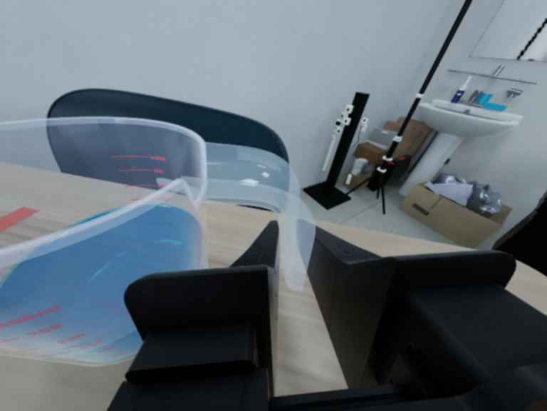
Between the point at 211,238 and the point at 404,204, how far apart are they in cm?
171.8

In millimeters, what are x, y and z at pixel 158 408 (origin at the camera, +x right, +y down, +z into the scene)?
(-20, 36, 32)

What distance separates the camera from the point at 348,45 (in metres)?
1.04

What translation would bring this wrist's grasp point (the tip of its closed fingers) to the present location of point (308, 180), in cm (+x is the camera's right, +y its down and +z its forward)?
(30.3, -24.1, 148.6)

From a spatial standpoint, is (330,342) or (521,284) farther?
(521,284)

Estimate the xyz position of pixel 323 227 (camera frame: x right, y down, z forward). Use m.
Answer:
(0.057, 0.026, 0.203)

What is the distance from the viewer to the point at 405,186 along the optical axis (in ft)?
5.42

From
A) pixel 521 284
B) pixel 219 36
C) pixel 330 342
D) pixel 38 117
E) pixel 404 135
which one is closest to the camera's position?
pixel 330 342

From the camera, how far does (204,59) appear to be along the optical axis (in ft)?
2.35

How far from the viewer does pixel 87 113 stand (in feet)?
1.02

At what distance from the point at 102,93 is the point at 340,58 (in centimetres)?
122.9

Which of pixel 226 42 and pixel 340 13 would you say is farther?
pixel 340 13

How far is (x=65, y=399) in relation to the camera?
9.1 cm

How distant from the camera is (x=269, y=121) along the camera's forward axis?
40.98 inches

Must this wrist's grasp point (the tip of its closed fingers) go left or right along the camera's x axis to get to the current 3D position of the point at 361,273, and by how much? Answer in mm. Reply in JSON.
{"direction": "right", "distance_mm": 17}

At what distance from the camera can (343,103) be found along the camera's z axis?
4.231 feet

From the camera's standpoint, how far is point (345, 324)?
59mm

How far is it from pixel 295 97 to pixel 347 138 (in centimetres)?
44.9

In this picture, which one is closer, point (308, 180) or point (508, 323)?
point (508, 323)

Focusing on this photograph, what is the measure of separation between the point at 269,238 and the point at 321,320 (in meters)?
0.09

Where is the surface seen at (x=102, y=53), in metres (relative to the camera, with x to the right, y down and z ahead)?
(-0.546, -0.482, 0.567)

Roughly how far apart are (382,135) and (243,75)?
1343mm

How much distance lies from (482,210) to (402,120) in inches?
35.47

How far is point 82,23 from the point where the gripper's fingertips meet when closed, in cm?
87.9

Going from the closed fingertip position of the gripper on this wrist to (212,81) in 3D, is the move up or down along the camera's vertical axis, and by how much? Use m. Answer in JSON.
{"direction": "up", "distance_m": 0.551}

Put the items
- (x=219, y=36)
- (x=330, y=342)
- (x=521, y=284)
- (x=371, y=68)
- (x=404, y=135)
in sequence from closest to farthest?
(x=330, y=342)
(x=521, y=284)
(x=219, y=36)
(x=371, y=68)
(x=404, y=135)

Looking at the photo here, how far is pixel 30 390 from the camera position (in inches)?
3.61
